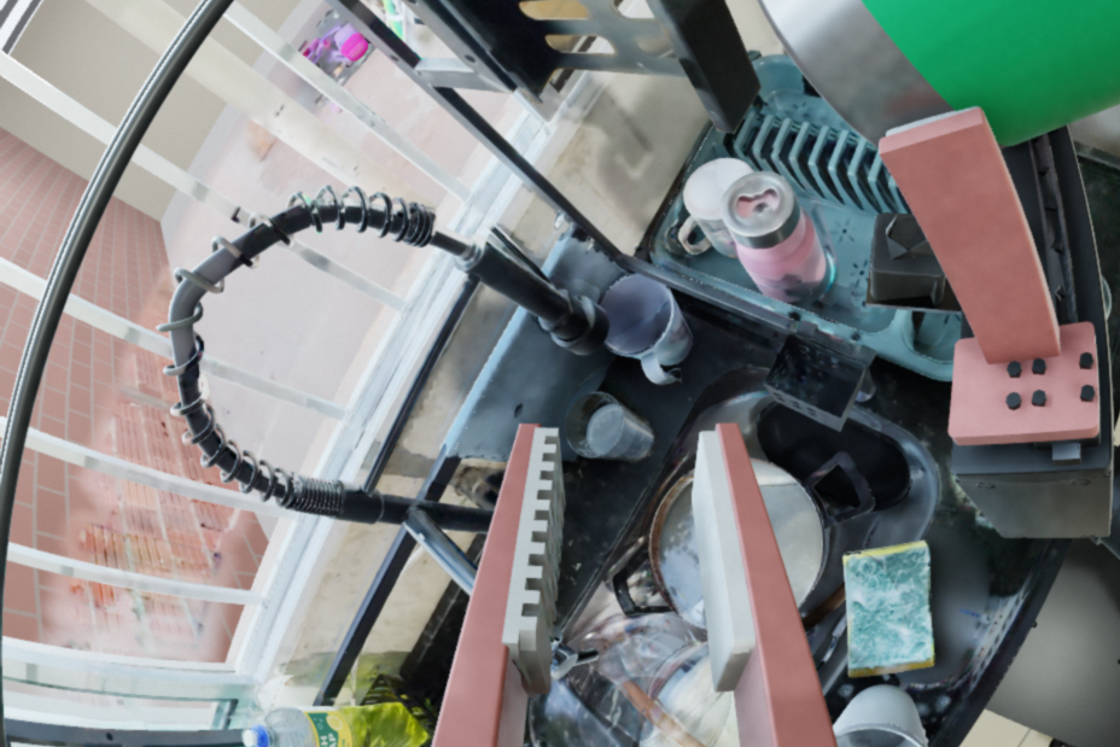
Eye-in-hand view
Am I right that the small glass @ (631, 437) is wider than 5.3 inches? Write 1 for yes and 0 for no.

0

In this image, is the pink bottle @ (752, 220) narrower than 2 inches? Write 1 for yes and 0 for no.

0

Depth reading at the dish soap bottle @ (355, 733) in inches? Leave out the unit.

16

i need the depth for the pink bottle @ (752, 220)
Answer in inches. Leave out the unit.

20

